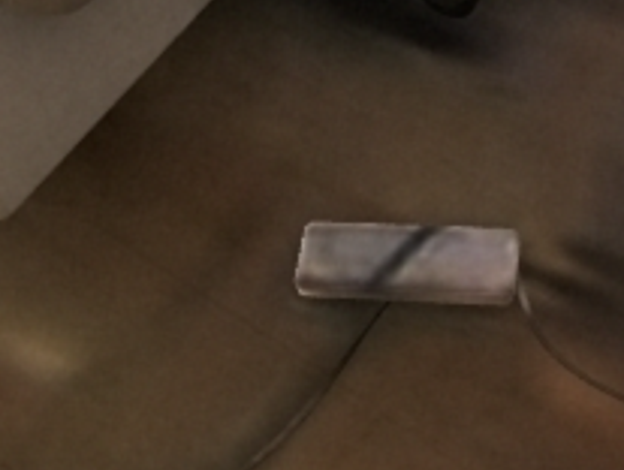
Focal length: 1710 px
**Question:** What's the distance to point 459,293 from the camera position? [m]
**Answer:** About 1.21 metres

**Question:** Looking at this photo, what's the depth of the power adapter seen at 351,245? [m]
**Answer:** About 1.25 metres

**Question:** What's the range from the camera to point 504,236? [m]
**Answer:** About 1.22 metres

**Question:** how far away is point 423,239 from the camera in this shot
[m]
**Answer:** About 1.24 metres

**Question:** How far apart, point to point, are point 423,239 and the power adapter seen at 351,245? [m]
**Answer:** About 0.05 metres

**Question:** Checking: how far is point 501,257 from my camera right now? [m]
**Answer:** About 1.22 metres

**Question:** What distance separates point 550,344 from the camera? [m]
**Answer:** About 1.21 metres

